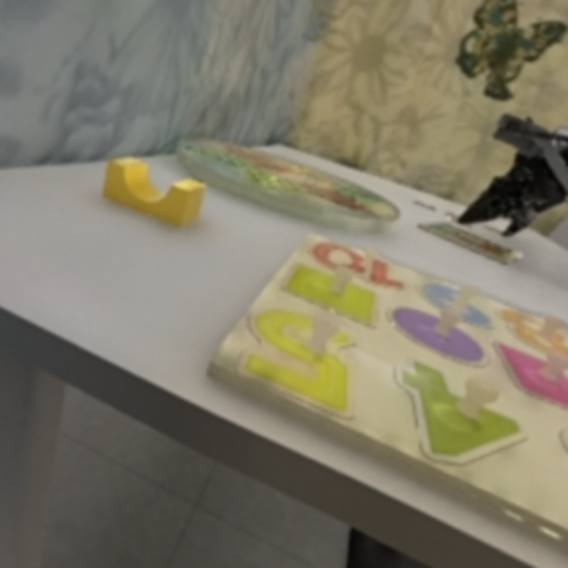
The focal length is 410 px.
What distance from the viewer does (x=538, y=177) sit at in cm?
51.0

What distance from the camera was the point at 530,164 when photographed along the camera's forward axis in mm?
520

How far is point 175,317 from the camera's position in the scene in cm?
16.7

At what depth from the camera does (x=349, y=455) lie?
0.135 meters

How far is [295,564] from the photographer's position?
0.890 m

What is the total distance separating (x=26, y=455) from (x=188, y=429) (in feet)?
0.613

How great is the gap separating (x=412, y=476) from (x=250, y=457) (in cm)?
5.1

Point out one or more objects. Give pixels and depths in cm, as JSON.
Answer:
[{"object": "yellow block", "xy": [130, 181], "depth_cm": 26.1}]

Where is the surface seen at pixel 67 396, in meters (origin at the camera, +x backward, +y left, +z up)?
(-1.016, 0.608, -0.299)

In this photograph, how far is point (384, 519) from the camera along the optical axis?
13.0cm

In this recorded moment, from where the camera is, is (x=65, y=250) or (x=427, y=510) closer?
(x=427, y=510)

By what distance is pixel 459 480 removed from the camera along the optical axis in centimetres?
13.5

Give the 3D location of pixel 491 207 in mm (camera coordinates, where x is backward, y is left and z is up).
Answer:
(-532, -226, 93)

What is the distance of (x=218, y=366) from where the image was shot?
0.452ft

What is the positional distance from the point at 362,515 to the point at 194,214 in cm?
21.1
